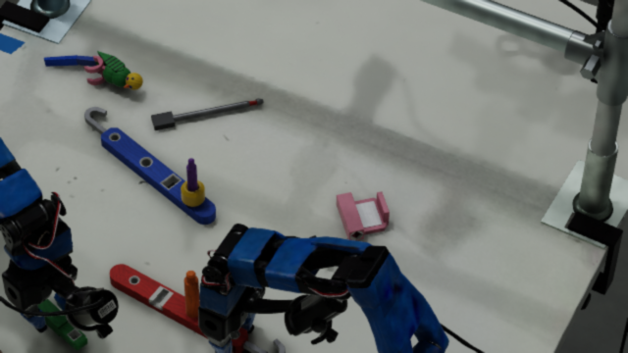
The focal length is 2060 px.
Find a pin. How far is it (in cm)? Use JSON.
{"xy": [166, 123], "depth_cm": 233.2}
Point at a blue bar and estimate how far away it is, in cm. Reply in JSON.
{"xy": [127, 154], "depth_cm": 229.4}
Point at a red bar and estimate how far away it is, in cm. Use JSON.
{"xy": [140, 289], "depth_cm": 217.4}
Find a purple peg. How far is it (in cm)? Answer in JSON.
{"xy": [190, 173], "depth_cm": 221.0}
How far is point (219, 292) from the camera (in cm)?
201.1
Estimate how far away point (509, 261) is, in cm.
222.2
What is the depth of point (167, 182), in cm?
227.6
